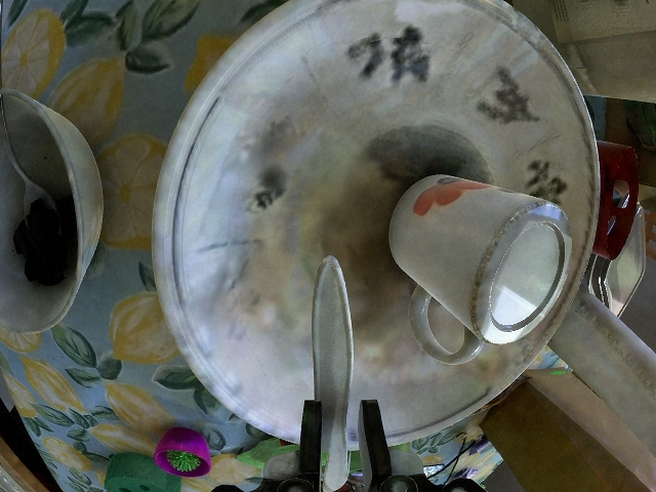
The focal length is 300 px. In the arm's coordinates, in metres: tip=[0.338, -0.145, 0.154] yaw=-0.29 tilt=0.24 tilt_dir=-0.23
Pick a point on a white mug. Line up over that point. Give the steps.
White mug: at (474, 245)
Going straight down, the gripper lands at: (300, 300)
Gap right in the image ≈ 0.069 m
Gap up in the image ≈ 0.062 m
Image right, in the arm's axes = (cos(yaw), sin(yaw)) = (cos(-0.29), sin(-0.29)) = (0.958, -0.286)
Image up, in the arm's axes = (-sin(yaw), cos(yaw)) = (0.286, 0.958)
Move = gap right · image right + gap up · image up = 0.069 · (0.958, -0.286) + 0.062 · (0.286, 0.958) = (0.084, 0.040) m
Target = tip + move = (0.338, -0.145) + (0.084, 0.040) = (0.422, -0.105) m
Distance to move = √(0.084² + 0.040²) = 0.093 m
Lined up to begin with (within 0.02 m)? 0.093 ≥ 0.02, so no
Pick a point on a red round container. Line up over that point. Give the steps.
Red round container: at (620, 156)
Going straight down, the gripper lands at: (300, 300)
Gap right in the image ≈ 0.275 m
Gap up in the image ≈ 0.123 m
Image right, in the arm's axes = (cos(yaw), sin(yaw)) = (cos(-0.29), sin(-0.29)) = (0.958, -0.286)
Image up, in the arm's axes = (-sin(yaw), cos(yaw)) = (0.286, 0.958)
Move = gap right · image right + gap up · image up = 0.275 · (0.958, -0.286) + 0.123 · (0.286, 0.958) = (0.299, 0.039) m
Target = tip + move = (0.338, -0.145) + (0.299, 0.039) = (0.637, -0.106) m
Distance to move = √(0.299² + 0.039²) = 0.302 m
Lined up to begin with (within 0.02 m)? 0.302 ≥ 0.02, so no
